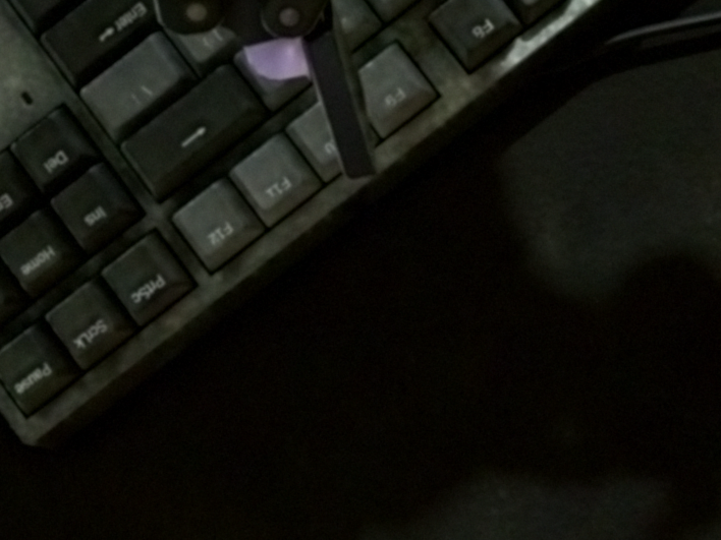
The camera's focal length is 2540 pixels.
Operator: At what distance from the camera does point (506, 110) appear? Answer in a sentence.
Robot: The distance from the camera to point (506, 110) is 68.6 centimetres.
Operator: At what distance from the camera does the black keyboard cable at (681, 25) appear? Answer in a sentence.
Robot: The distance from the camera to the black keyboard cable at (681, 25) is 67.1 centimetres.
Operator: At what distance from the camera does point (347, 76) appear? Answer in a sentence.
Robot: The distance from the camera to point (347, 76) is 53.9 centimetres.
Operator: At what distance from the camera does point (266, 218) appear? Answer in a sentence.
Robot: The distance from the camera to point (266, 218) is 65.9 centimetres.
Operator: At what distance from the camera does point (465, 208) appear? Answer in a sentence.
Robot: The distance from the camera to point (465, 208) is 68.6 centimetres.
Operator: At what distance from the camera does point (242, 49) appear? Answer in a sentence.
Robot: The distance from the camera to point (242, 49) is 68.1 centimetres.
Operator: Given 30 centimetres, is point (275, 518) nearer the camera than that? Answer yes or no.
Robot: no
